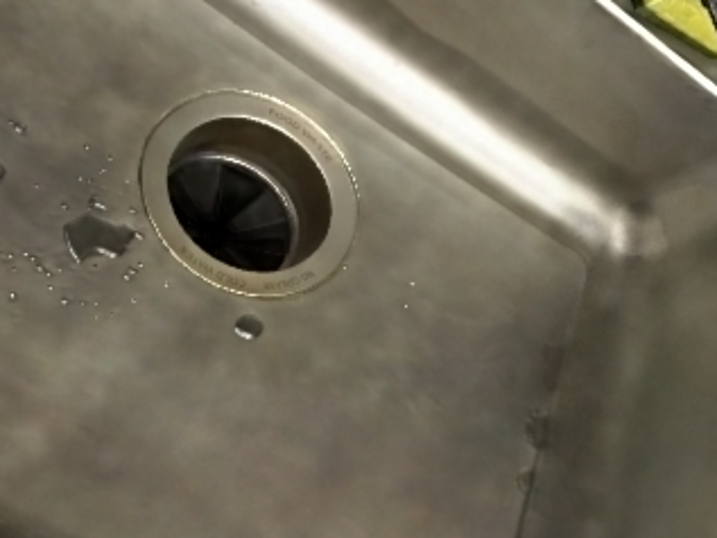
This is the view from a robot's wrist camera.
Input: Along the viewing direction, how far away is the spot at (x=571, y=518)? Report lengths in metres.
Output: Estimated at 0.509m.
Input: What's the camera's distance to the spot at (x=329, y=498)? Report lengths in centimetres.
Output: Close to 46.5cm.
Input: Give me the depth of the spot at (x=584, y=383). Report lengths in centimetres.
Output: That's 55.6cm.
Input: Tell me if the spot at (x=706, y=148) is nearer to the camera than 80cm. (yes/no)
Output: Yes.
